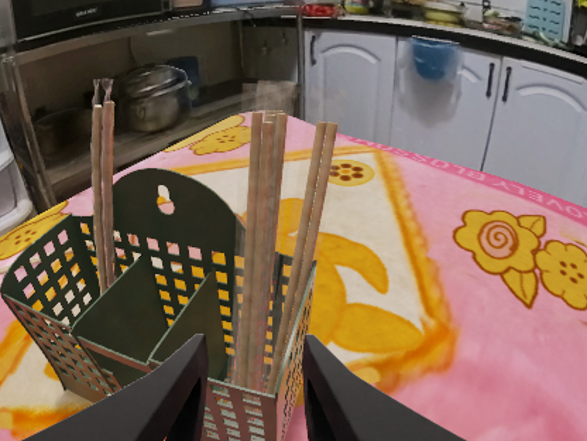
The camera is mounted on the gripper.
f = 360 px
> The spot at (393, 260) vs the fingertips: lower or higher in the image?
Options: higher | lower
higher
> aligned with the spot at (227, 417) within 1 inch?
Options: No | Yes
No
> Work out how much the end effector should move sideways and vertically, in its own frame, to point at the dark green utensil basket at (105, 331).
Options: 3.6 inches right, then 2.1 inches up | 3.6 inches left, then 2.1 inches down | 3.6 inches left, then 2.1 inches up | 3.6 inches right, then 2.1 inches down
3.6 inches left, then 2.1 inches down
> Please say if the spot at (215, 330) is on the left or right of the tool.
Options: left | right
left
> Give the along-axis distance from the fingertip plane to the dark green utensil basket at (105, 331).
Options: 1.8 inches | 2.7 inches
2.7 inches
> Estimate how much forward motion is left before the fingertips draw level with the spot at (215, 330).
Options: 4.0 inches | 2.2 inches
4.0 inches
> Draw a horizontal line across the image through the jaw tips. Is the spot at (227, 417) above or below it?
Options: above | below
below
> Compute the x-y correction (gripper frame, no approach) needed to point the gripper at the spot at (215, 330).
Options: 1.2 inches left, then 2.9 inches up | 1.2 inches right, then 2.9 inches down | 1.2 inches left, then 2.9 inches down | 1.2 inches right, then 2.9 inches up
1.2 inches left, then 2.9 inches down
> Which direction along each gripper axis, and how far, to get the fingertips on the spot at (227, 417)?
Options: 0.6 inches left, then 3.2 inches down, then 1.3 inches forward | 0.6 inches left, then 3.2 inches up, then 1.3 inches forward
0.6 inches left, then 3.2 inches down, then 1.3 inches forward
